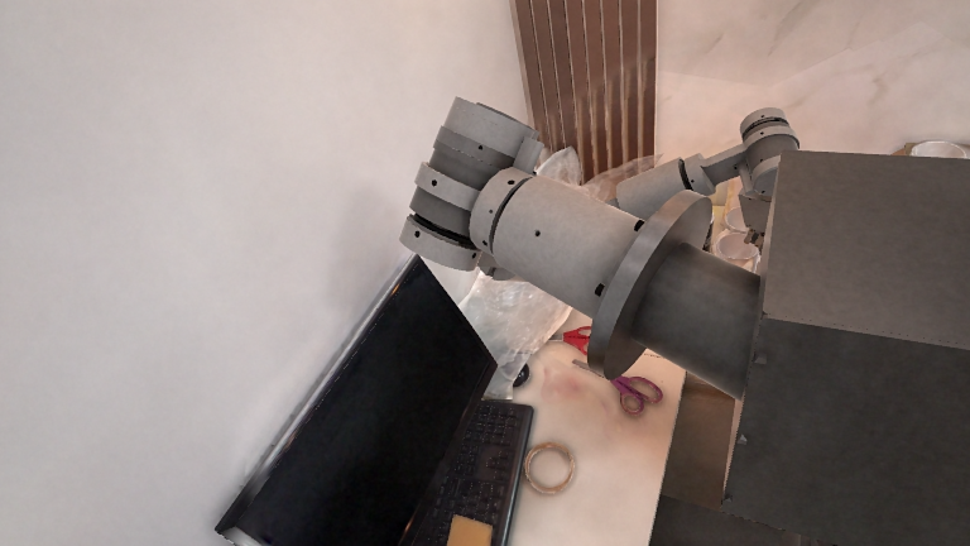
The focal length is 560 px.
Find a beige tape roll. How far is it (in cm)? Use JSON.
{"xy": [548, 491], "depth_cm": 94.1}
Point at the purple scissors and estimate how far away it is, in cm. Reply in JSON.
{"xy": [620, 383], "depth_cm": 106.2}
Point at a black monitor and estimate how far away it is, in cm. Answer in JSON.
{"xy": [374, 430], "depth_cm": 82.3}
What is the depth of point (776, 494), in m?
0.433
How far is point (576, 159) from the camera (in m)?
1.321
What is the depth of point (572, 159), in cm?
132.4
